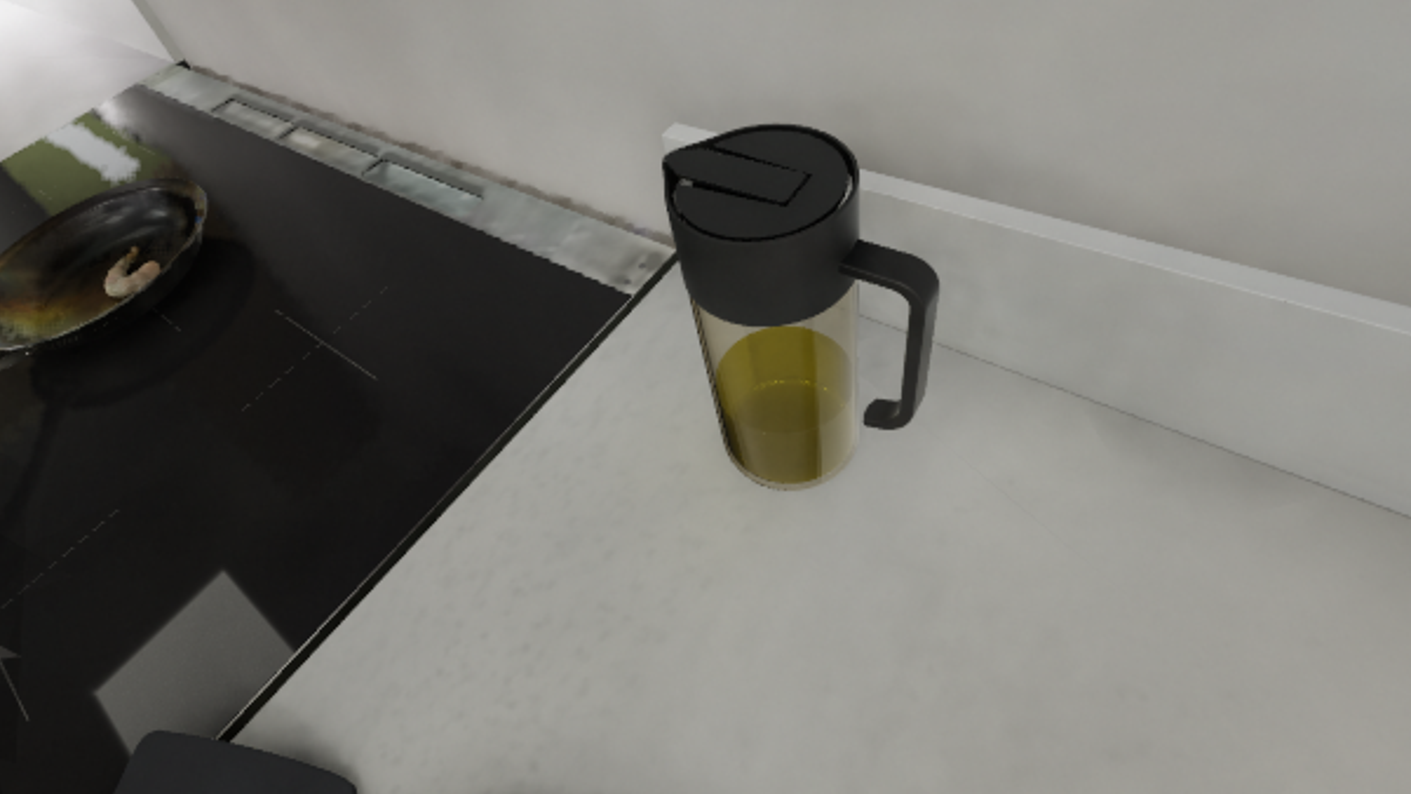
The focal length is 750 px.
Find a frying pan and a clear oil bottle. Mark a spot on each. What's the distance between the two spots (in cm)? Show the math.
Frying pan: pixel (24, 294), depth ≈ 68.6 cm
Clear oil bottle: pixel (778, 407), depth ≈ 34.9 cm
Gap in the image plane ≈ 62.3 cm
Depth gap = 68.6 - 34.9 = 33.7 cm
Straight-line distance = √(gap in the image plane² + depth gap²) = √(62.3² + 33.7²) = 70.8 cm
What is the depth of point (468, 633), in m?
0.391
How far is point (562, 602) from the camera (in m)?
0.391
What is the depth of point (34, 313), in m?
0.675
